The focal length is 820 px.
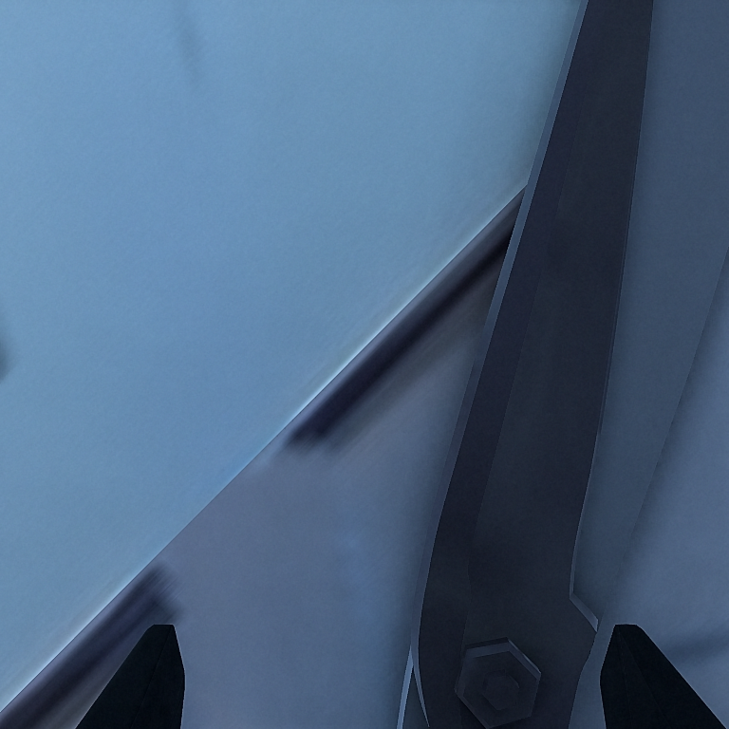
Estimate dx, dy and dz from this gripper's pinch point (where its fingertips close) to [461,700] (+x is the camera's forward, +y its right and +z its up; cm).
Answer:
(1.5, 1.2, -1.4)

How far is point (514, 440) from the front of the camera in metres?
0.13

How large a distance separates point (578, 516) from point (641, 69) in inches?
2.80

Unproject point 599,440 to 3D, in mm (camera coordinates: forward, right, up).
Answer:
(136, 39, -13)

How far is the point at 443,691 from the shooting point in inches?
5.29

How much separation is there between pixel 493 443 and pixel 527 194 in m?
0.04

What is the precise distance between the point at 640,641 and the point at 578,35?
0.09 metres

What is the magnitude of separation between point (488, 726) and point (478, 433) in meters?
0.05

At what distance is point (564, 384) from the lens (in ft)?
0.43

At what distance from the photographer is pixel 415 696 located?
14.1 cm

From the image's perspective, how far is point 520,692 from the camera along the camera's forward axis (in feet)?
0.43

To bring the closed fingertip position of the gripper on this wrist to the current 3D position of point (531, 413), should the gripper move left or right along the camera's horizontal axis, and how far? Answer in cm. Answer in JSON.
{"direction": "right", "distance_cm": 2.2}

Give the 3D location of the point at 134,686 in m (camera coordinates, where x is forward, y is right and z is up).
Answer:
(0.100, -0.028, -0.039)

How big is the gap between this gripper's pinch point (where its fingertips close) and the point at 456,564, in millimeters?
20

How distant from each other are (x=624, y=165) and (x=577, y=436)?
0.04 m

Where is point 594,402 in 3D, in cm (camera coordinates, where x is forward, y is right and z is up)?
(13.3, 3.7, -0.6)

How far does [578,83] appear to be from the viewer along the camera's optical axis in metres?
0.12

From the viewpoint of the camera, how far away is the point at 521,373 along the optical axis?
12.7cm

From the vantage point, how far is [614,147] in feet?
0.41

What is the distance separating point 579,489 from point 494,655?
0.03m

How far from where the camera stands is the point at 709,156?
0.426 feet

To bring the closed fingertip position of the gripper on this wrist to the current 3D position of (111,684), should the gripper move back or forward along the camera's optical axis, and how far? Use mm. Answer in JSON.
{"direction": "back", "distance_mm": 18}
